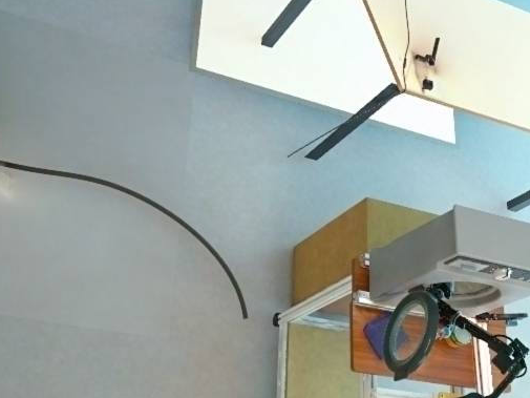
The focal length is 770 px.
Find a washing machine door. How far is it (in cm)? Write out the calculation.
Position in the image: (403, 342)
Opposite edges: (394, 373), (427, 292)
Apparent span = √((427 − 394)² + (373 − 292)²) = 87 px
True span ≈ 24.4 cm
Distance from the camera = focal length × true span ÷ apparent span = 770 × 24.4 ÷ 87 = 216.0 cm
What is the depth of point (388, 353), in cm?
223.0
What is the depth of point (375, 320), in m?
2.404
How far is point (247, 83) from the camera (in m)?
3.468
